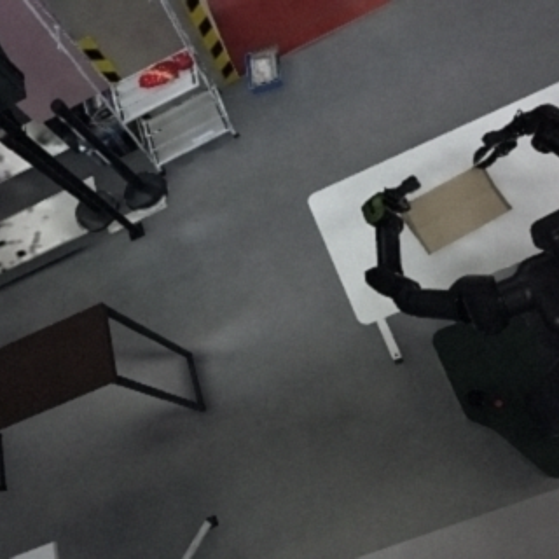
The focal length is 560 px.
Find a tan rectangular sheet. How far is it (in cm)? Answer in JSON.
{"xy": [458, 198], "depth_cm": 206.0}
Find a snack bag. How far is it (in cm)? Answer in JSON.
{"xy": [161, 69], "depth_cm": 316.8}
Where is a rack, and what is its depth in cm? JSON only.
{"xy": [187, 131], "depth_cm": 352.7}
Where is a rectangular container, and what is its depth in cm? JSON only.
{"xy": [275, 56], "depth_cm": 350.2}
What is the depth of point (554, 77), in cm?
299.7
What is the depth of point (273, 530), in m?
2.630
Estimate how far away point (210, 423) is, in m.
2.904
